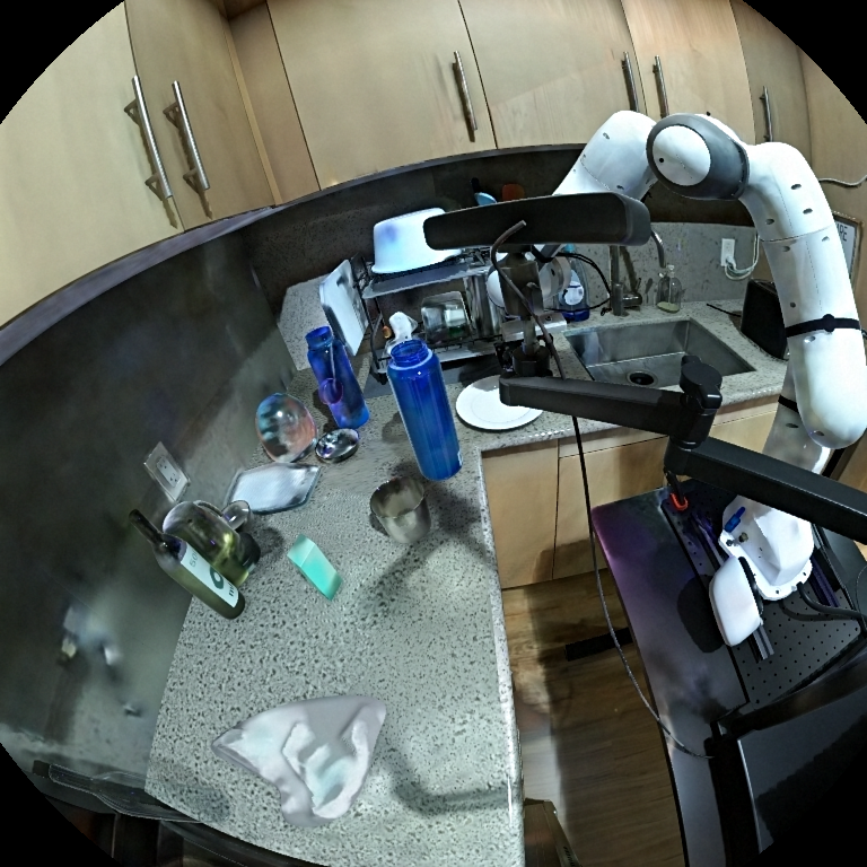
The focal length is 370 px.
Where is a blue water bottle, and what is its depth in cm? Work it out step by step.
Position in the image: (436, 434)
Edge pixels: (401, 416), (450, 404)
Span in the image = √((450 - 401)² + (416 - 404)²) = 50 px
True span ≈ 9.0 cm
Distance = focal length · true span / span in the image = 370 · 9.0 / 50 = 66.6 cm
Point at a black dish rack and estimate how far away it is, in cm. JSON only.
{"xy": [437, 277], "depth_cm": 97.2}
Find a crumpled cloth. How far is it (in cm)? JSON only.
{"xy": [317, 741], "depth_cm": 37.0}
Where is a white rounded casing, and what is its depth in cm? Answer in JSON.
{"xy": [732, 603], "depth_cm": 35.0}
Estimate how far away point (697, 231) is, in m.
0.955
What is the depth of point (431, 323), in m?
1.033
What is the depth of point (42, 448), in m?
0.336
